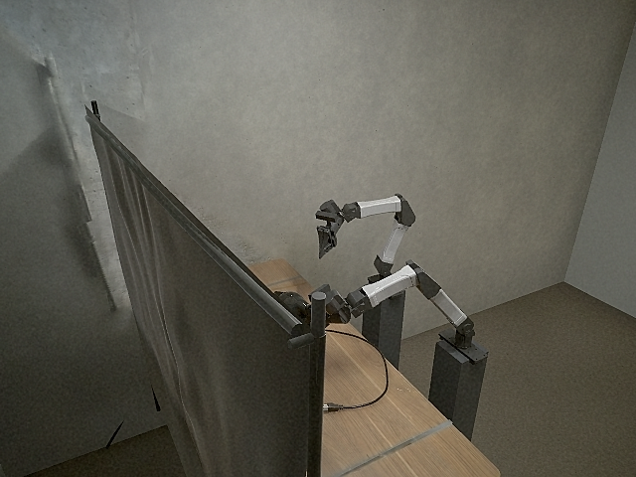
Depth reading at the kettle power cable seen at (330,408)? Roughly is fine. Write numbers in words.
Answer:
One hundred fifty-one centimetres
checking depth order, the spot at (157,118) or the spot at (491,23) nearer the camera?
Answer:
The spot at (157,118)
Has the spot at (228,326) got more than 34 centimetres of space between it and the camera?
Answer:
Yep
Tell me the distance from the viewpoint to the spot at (447,58). Roughly is fine. Write numbers in words.
Answer:
Two hundred forty-nine centimetres
Can you estimate how far the kettle power cable seen at (330,408) is from the spot at (51,403)? Roughly is fine. Write numbers in words.
Answer:
One hundred forty-seven centimetres
what depth is the spot at (38,75) at
Roughly is fine. Write numbers in words.
Answer:
One hundred sixty-eight centimetres
Let me check the distance from the spot at (367,158) to the spot at (38,75). Roughly is fine. Write numbers in words.
Answer:
One hundred fifty-two centimetres
Tell me the distance from the viewpoint to the spot at (51,403). Roughly is fine. Write numbers in words.
Answer:
Two hundred nineteen centimetres
